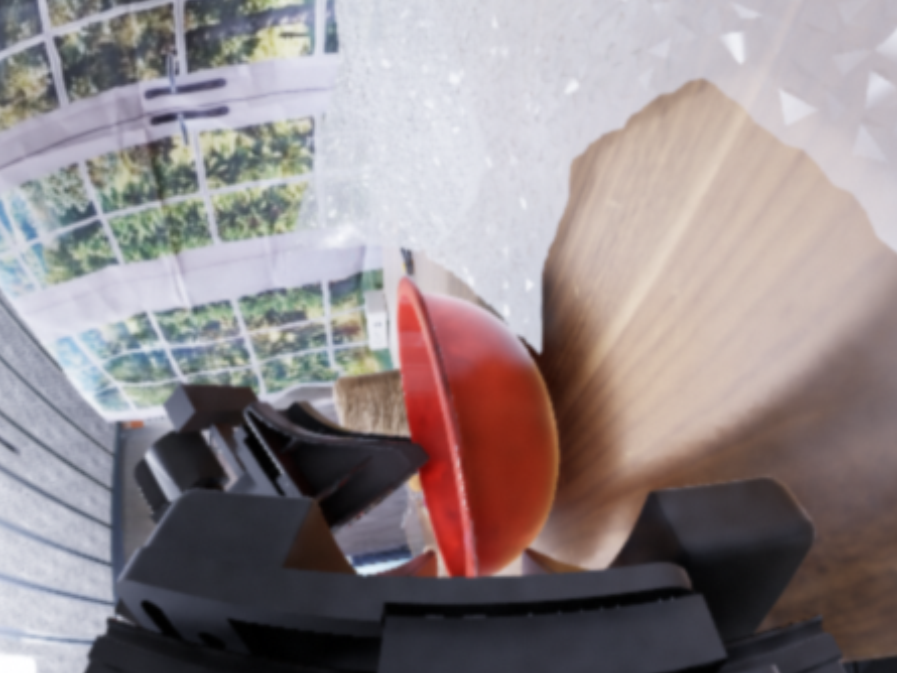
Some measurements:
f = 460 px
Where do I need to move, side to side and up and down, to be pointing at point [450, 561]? Left: 1.4 centimeters; down: 7.7 centimeters.
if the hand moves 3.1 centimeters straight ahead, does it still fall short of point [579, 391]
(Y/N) Y.
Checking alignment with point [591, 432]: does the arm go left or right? Right.
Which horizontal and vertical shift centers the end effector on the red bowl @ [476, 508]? Left: 0.1 centimeters; up: 1.3 centimeters.
